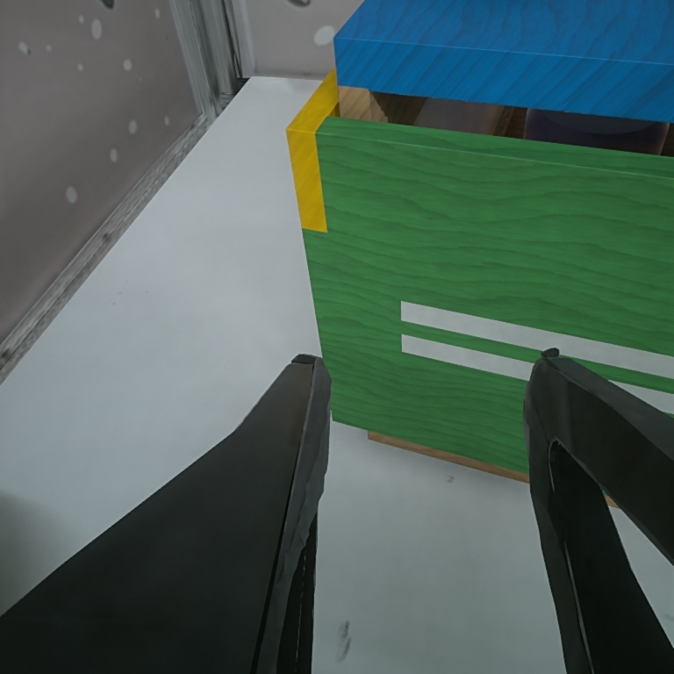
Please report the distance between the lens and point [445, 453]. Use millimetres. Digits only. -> 248
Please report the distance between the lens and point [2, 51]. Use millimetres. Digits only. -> 349
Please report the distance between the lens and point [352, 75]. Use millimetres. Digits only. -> 148
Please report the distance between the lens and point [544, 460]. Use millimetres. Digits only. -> 96
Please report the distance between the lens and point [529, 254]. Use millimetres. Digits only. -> 154
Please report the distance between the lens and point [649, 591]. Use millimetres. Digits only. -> 214
